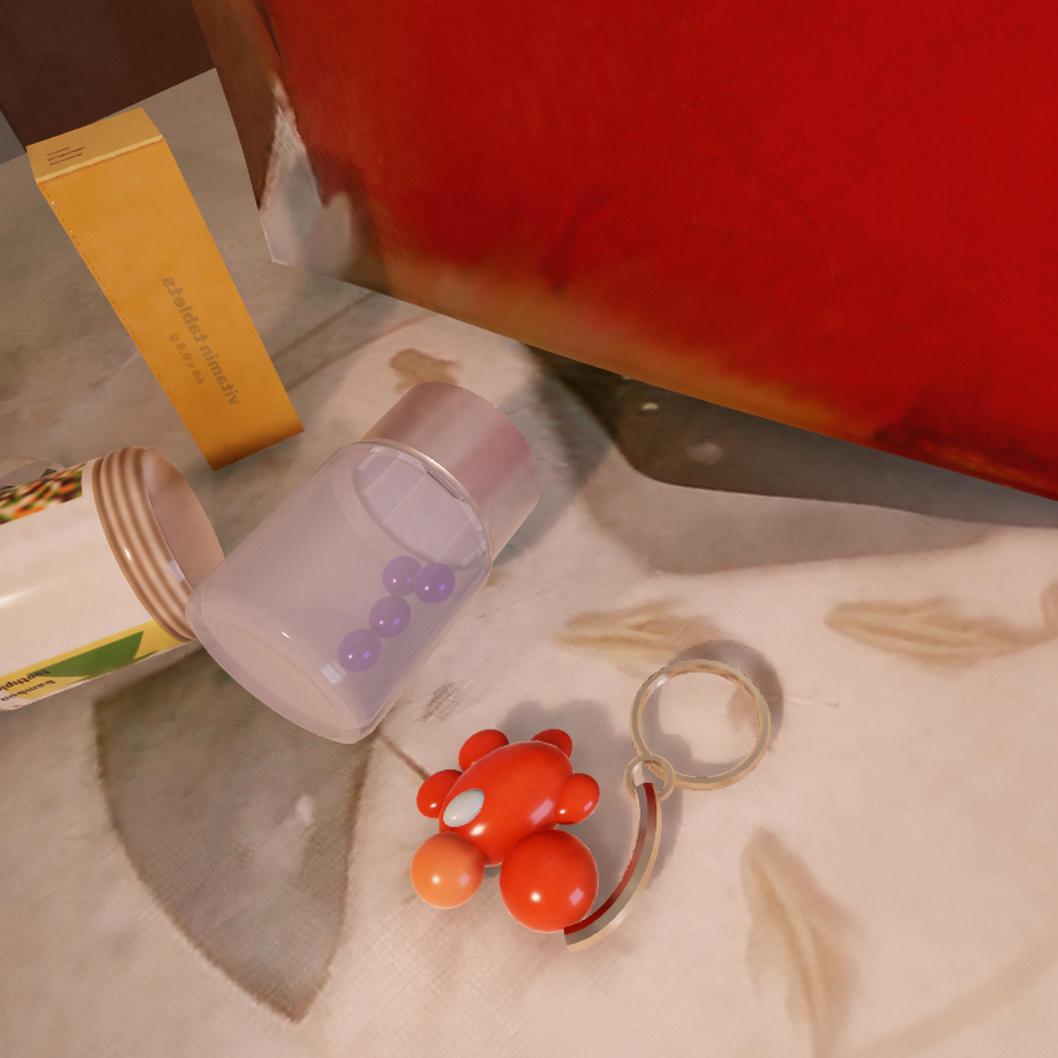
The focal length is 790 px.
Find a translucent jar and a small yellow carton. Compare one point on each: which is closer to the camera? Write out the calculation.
Translucent jar: at (345, 594), depth ~ 13.2 cm
Small yellow carton: at (138, 202), depth ~ 17.5 cm
Compare the depths: 13.2 < 17.5
Answer: translucent jar
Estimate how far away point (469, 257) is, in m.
0.231
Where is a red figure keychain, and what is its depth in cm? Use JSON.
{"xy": [498, 784], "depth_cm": 12.7}
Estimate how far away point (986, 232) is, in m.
0.139
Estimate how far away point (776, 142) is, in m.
0.152
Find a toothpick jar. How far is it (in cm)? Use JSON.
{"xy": [53, 555], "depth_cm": 14.8}
